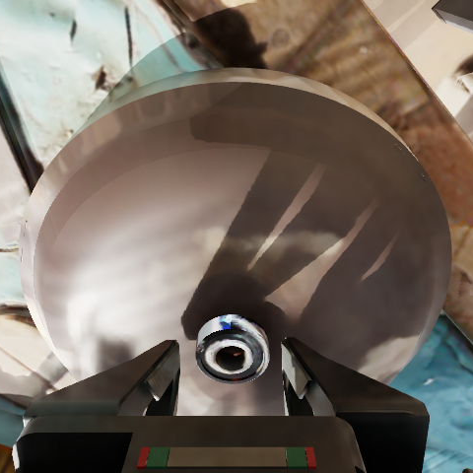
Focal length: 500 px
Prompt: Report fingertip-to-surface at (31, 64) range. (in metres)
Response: Roughly 0.138 meters

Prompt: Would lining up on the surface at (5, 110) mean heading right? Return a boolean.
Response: False

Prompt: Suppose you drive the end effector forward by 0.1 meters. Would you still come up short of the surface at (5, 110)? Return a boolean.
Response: False

